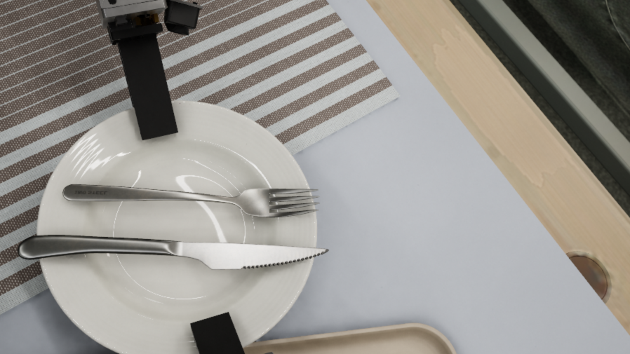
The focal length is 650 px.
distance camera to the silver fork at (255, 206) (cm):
51.2
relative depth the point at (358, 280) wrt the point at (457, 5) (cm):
-100.9
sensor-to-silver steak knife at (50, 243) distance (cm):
46.0
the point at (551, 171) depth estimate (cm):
67.3
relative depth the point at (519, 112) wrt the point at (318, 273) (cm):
13.2
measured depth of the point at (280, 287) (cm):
48.9
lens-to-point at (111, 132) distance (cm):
51.0
